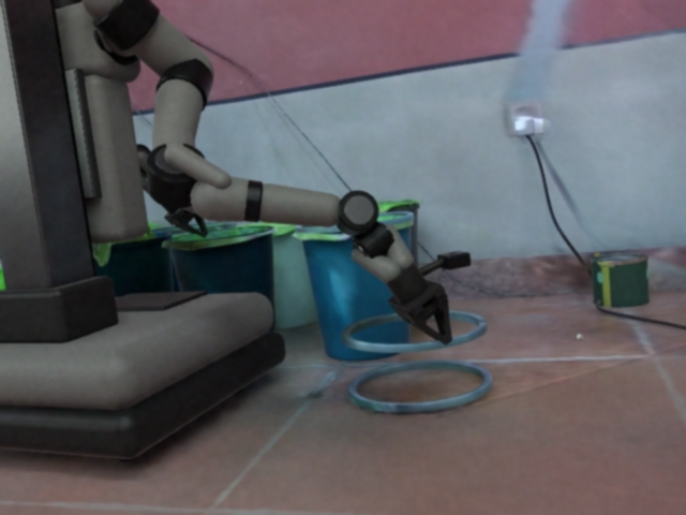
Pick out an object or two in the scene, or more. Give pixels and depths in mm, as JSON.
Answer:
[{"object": "loose grey bucket ring", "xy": [373, 403], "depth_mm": 1162}, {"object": "small paint can", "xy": [629, 291], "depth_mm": 1687}]

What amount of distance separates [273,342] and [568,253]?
932 mm

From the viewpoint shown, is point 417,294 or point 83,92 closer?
point 417,294

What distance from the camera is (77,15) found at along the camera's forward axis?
116.2cm

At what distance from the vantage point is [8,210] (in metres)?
1.101

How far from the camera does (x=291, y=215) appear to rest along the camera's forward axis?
1050 millimetres

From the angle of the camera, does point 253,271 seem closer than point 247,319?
No

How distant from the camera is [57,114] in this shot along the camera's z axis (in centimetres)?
112.3

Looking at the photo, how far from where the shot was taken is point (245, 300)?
1.311 meters

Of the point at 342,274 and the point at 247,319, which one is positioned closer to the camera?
the point at 247,319

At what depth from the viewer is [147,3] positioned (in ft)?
3.702

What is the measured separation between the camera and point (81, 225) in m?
1.160

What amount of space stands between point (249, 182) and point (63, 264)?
342 mm

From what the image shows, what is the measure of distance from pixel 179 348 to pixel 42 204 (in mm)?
311

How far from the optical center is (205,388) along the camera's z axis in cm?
113.0

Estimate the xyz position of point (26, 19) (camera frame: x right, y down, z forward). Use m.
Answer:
(-0.492, -0.369, 1.074)

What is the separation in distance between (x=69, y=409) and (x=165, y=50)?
598mm

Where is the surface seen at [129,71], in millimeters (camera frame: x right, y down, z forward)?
(-378, -328, 1221)
